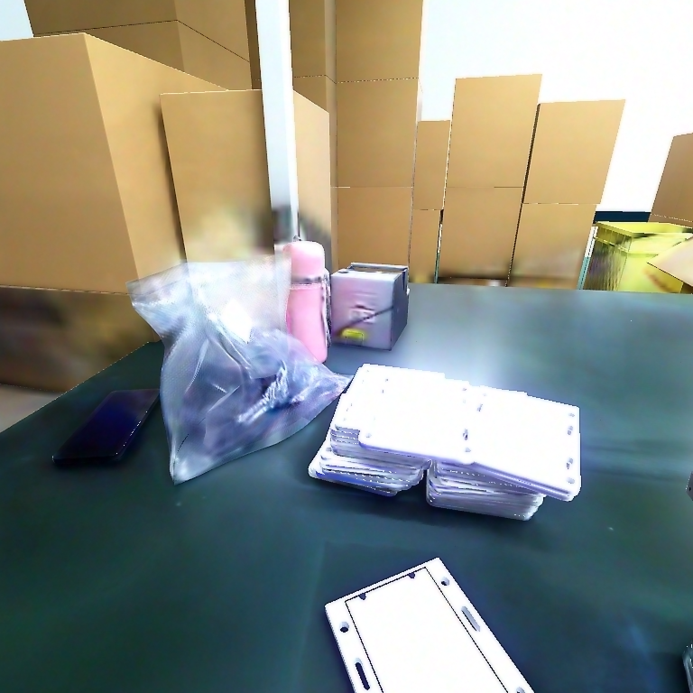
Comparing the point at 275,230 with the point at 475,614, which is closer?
the point at 475,614

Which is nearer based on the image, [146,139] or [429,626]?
[429,626]

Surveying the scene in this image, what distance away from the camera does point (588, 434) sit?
0.514 metres

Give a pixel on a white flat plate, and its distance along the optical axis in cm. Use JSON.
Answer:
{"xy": [421, 615], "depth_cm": 29.1}

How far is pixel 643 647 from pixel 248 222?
811 millimetres

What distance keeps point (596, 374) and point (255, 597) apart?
0.636 metres

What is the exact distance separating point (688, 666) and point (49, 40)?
1.057 m

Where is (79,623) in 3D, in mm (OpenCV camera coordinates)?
(-206, 214, 299)

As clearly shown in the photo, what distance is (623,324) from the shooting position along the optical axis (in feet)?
2.933

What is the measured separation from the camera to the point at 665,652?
27.9 cm

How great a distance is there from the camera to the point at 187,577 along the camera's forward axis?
1.089 ft

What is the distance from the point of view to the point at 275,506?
15.88 inches

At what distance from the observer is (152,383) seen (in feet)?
2.119

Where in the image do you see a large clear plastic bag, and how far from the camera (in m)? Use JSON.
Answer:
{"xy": [209, 305], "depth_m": 0.474}

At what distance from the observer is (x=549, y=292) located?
44.75 inches

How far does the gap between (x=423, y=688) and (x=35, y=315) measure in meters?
0.978

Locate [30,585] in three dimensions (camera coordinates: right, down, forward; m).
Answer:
(-0.267, 0.201, 0.326)

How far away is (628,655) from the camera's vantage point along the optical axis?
10.92 inches

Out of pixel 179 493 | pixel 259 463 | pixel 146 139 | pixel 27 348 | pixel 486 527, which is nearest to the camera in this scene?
pixel 486 527
